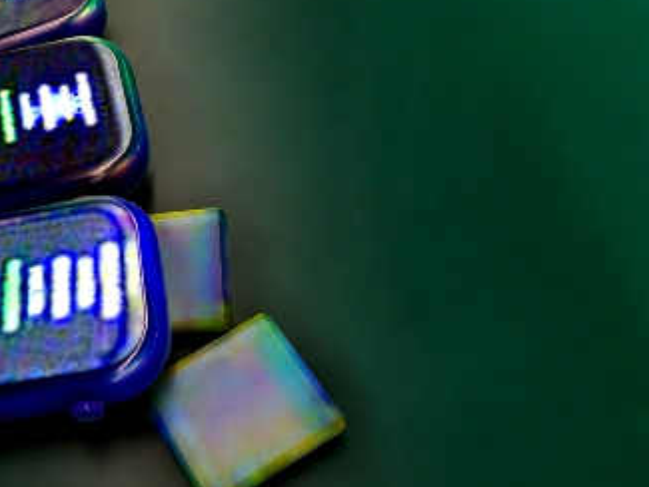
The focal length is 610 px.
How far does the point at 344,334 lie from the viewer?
0.128 metres

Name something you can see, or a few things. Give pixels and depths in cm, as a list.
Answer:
- smartwatch [16,144]: 11.3 cm

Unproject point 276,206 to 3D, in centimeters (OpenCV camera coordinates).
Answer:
(-1.2, -0.8, 13.9)

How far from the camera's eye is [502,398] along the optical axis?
129 millimetres

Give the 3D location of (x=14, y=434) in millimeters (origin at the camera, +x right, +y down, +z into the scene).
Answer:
(-58, 37, 104)

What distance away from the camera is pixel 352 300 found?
13.2cm

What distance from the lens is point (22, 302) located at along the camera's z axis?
3.91 inches

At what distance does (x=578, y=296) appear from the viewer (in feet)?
0.471

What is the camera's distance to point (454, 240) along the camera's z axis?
0.472ft

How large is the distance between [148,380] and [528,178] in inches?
3.90

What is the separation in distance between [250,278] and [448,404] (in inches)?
1.76

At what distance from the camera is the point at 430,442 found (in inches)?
4.80

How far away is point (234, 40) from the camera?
0.159m

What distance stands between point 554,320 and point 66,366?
0.320 feet
